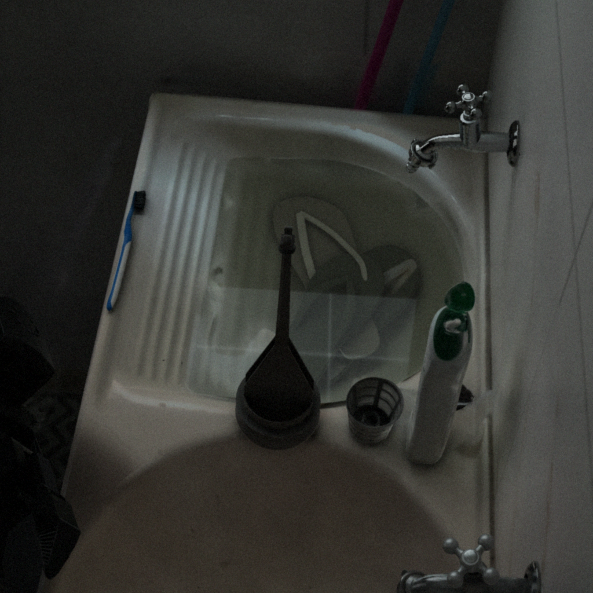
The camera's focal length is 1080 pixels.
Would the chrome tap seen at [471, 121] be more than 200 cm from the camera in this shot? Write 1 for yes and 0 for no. 0
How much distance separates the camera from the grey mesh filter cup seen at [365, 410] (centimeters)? 127
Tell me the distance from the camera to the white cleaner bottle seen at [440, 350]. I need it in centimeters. 106
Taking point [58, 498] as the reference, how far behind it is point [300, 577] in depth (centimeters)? 34
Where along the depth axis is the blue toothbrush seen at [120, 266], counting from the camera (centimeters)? 137
